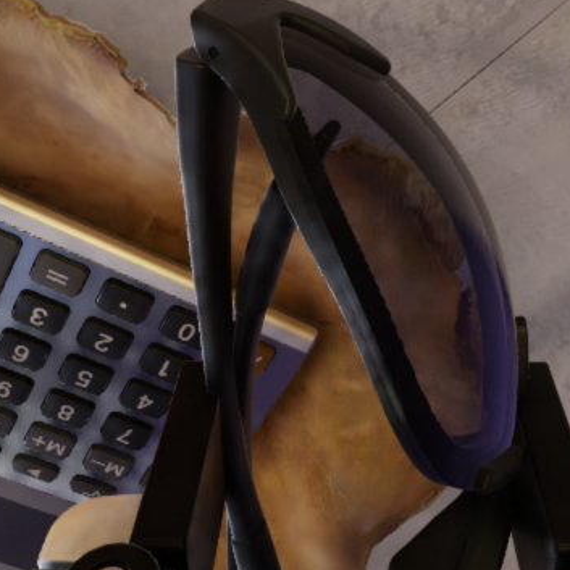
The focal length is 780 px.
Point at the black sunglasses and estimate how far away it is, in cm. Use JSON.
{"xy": [331, 144], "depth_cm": 8.9}
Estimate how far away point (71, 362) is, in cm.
20.9
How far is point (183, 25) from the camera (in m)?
0.203
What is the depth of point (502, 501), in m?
0.120
